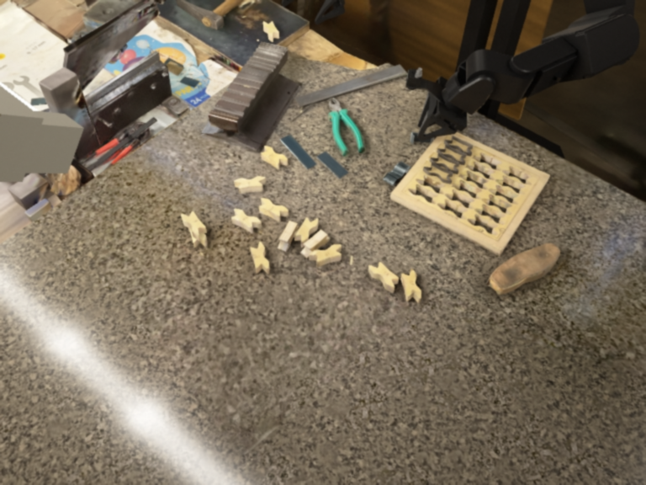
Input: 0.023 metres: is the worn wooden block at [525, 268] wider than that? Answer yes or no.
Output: yes
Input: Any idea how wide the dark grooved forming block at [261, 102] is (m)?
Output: 0.12
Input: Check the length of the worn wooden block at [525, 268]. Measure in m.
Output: 0.14
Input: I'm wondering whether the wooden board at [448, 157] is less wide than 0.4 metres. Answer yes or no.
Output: yes
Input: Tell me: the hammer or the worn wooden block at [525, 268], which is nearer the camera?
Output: worn wooden block
